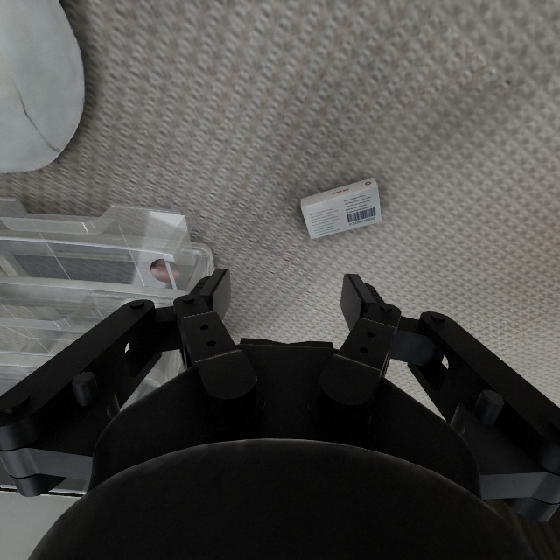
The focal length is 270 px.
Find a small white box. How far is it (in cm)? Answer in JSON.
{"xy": [346, 211], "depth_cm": 20.4}
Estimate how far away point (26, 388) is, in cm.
6.8
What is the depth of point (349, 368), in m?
0.067
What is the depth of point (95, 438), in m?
0.064
